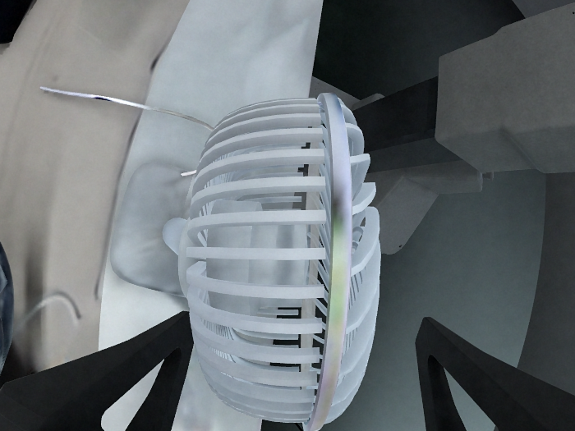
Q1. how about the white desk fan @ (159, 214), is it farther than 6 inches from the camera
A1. yep

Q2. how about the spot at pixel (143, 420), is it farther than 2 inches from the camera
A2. yep

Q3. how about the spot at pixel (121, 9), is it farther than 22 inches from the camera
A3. nope

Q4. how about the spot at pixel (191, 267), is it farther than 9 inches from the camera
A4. nope

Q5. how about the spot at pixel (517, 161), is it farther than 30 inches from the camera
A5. nope

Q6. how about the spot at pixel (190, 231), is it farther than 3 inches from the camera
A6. yep

